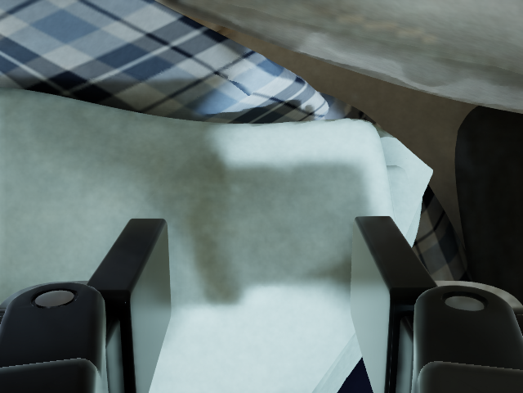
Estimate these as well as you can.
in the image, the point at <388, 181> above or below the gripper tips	Above
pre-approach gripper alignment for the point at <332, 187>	Right: 18mm and up: 7mm
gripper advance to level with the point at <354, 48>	43mm
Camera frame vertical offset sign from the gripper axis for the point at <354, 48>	Up
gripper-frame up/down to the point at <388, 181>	Up: 8mm
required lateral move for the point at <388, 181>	Right
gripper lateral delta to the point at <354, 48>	Right: 23mm
